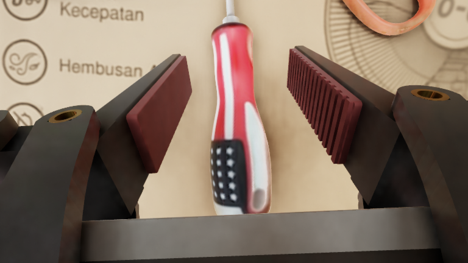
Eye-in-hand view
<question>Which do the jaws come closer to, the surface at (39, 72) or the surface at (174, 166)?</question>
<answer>surface at (174, 166)</answer>
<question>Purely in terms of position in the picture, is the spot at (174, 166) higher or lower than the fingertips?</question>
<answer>lower</answer>
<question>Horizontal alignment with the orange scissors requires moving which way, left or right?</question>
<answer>right</answer>
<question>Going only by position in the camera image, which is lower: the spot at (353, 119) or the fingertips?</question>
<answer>the spot at (353, 119)</answer>
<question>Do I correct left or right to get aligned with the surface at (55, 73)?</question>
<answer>left</answer>
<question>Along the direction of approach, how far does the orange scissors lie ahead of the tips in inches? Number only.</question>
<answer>1.9</answer>
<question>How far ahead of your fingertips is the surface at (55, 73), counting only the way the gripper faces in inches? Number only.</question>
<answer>1.8</answer>
